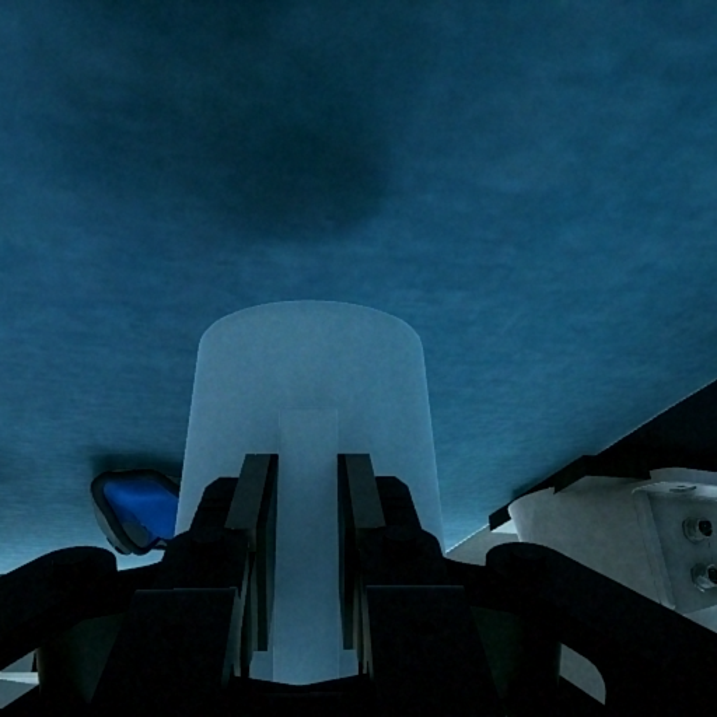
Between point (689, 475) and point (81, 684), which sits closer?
point (81, 684)

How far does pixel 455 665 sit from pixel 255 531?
0.051 m

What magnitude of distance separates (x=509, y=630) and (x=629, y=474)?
415mm

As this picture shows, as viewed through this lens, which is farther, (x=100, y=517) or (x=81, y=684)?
(x=100, y=517)

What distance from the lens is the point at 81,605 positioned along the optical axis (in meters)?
0.102

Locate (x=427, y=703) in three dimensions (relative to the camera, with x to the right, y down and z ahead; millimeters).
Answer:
(7, 33, 73)

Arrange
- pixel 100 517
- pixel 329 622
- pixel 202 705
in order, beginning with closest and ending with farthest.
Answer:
pixel 202 705 < pixel 329 622 < pixel 100 517

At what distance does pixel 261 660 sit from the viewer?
0.164 m

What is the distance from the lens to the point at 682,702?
0.086 metres

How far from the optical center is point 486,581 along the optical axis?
0.111m

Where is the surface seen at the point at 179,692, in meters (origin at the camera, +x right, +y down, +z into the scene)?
(-0.017, 0.032, 0.074)

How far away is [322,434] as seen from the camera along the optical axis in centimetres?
15.5

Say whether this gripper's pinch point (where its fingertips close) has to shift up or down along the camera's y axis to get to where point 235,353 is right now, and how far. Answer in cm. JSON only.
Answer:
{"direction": "up", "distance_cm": 3.2}

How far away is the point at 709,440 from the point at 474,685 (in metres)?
0.513

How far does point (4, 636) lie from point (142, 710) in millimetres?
30

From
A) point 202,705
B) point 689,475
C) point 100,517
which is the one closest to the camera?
point 202,705

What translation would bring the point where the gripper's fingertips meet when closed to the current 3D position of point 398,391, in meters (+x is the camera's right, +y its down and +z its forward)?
(0.020, -0.022, 0.043)

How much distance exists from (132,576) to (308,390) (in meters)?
0.079

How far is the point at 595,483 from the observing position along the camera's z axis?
503 mm

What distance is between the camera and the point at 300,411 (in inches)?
6.19

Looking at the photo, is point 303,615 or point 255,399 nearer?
point 303,615

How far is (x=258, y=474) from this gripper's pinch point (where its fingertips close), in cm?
1.6

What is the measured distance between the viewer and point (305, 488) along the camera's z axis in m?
0.151

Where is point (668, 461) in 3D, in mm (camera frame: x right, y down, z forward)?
(202, 67, 502)

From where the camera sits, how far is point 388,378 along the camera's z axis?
19.6 cm

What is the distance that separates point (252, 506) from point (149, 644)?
49 mm

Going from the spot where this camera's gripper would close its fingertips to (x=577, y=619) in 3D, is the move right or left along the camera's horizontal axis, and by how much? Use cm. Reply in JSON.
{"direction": "right", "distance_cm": 3.8}
